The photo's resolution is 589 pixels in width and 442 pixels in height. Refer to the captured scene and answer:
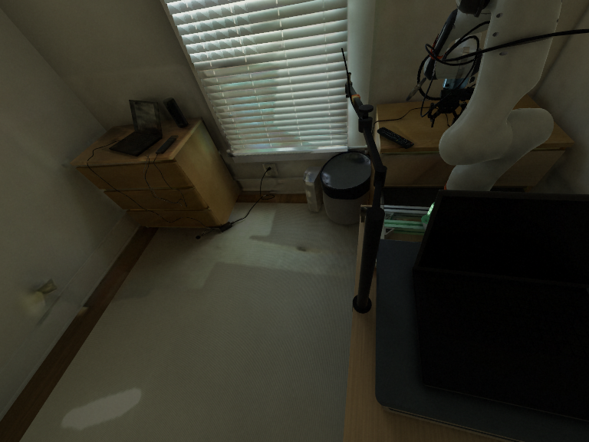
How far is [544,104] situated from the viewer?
1199 mm

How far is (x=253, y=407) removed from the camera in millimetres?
1197

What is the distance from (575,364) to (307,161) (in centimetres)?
171.4

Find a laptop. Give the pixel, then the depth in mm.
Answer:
[494, 321], 463 mm

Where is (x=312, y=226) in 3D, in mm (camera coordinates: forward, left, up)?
(1870, -158, -51)

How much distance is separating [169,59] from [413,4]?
1.395 metres

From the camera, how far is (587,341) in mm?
413

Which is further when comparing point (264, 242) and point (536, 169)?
point (264, 242)

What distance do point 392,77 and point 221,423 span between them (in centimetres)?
209.8

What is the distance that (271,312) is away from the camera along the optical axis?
1.489m

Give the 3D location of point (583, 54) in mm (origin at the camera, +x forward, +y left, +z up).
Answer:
(991, -1323, 756)

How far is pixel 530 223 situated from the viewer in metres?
0.404

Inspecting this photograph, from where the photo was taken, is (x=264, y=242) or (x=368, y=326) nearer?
(x=368, y=326)

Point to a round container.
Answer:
[347, 211]

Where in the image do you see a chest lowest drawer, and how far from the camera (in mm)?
[199, 215], 1888 mm

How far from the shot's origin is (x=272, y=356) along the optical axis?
1.328 metres

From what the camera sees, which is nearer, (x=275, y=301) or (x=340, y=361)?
(x=340, y=361)

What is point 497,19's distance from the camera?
437 millimetres

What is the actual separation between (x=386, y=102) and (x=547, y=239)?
1.291m

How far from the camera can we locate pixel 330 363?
4.106ft

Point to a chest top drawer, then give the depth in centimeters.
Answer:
(133, 172), 160.6 centimeters
